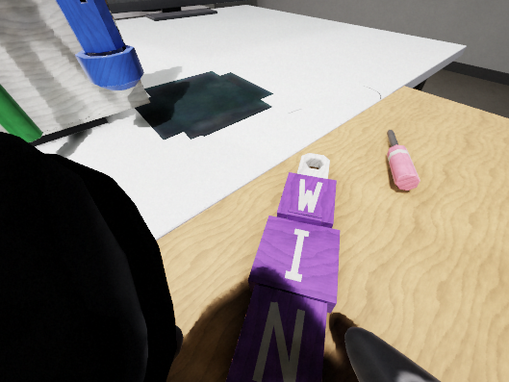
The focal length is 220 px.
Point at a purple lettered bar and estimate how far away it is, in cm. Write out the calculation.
Location: (290, 286)
Edge pixels: (250, 273), (337, 293)
Size in pixels = √((337 − 250)² + (293 − 273)²) = 89 px
Real size ≈ 4.2 cm
Distance = focal length × real size / size in pixels = 220 × 4.2 / 89 = 10.4 cm
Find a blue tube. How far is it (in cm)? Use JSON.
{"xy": [86, 24], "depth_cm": 15.2}
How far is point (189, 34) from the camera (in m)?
0.516
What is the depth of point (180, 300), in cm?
11.2
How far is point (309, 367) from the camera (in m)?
0.082
